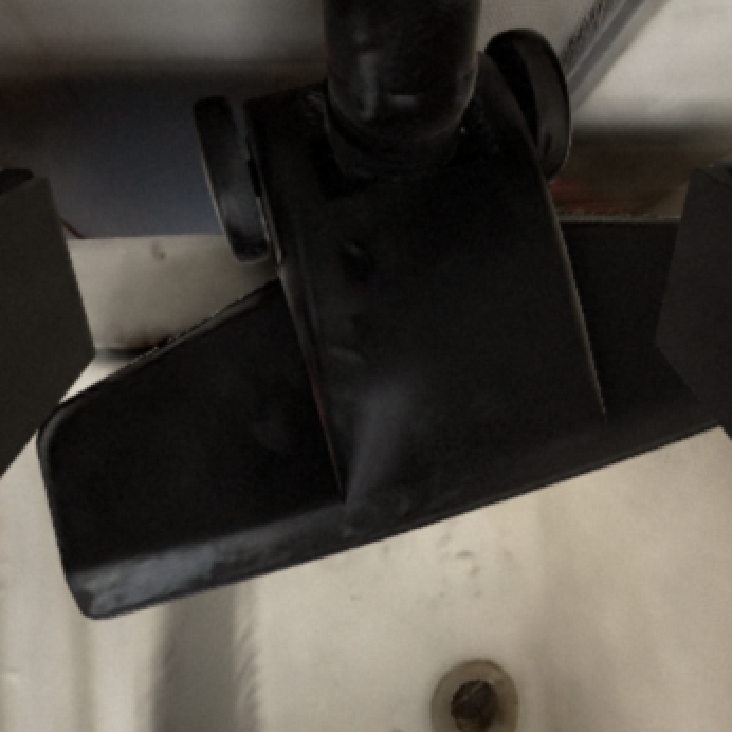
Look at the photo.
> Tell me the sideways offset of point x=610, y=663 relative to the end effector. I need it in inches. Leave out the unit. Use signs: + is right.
5
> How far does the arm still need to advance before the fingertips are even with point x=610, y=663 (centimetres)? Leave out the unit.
15
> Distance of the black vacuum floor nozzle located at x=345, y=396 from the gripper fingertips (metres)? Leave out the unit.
0.09
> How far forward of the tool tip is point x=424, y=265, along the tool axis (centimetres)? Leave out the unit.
8
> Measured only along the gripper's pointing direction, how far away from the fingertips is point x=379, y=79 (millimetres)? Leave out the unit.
72
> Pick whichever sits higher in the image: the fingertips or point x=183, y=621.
the fingertips
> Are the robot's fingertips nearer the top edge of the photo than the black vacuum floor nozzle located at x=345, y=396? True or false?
true
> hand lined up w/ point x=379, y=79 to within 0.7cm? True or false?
false
